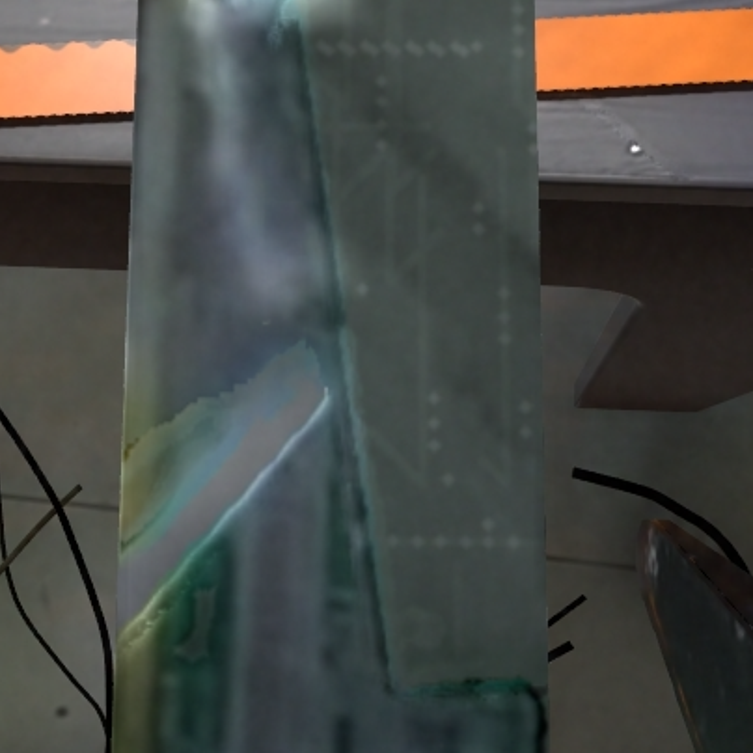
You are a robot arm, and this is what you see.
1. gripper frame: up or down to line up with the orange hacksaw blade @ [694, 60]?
up
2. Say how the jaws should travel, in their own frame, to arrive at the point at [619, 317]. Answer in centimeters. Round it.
11cm to the right; 7cm down; 26cm forward
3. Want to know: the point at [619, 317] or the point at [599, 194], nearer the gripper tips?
the point at [599, 194]
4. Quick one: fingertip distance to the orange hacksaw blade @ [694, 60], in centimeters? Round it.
15cm
